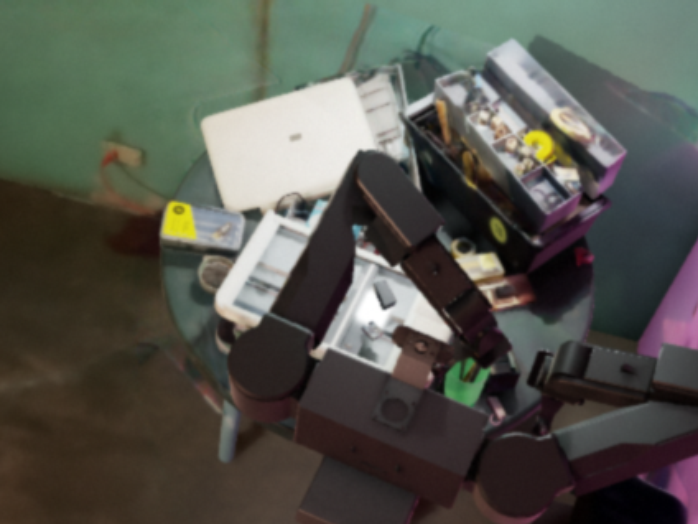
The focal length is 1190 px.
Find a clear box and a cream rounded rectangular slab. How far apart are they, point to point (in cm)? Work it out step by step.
Clear box: at (201, 223), depth ≈ 240.8 cm
Cream rounded rectangular slab: at (287, 159), depth ≈ 253.7 cm
Gap in the image plane ≈ 21.6 cm
Depth gap = 253.7 - 240.8 = 12.9 cm
Straight-line distance = √(gap in the image plane² + depth gap²) = √(21.6² + 12.9²) = 25.2 cm
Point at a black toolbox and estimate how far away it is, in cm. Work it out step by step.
Position in the image: (552, 213)
Opposite edges: (440, 77), (589, 229)
Span in the image = √((589 - 440)² + (229 - 77)²) = 213 px
Physical span ≈ 45.1 cm
Depth = focal length × physical span / span in the image = 1190 × 45.1 / 213 = 252.0 cm
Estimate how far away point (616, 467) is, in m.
1.717
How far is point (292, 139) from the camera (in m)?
2.562
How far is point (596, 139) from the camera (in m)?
2.448
